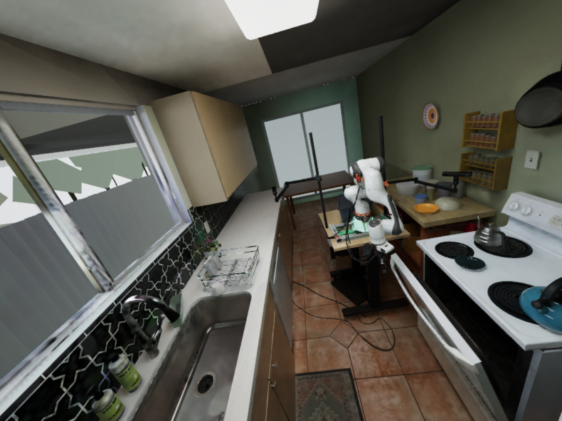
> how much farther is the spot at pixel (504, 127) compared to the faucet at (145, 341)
approx. 269 mm
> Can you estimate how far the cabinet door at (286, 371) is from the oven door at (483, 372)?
approx. 1046 mm
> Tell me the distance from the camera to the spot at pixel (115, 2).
approx. 781 mm
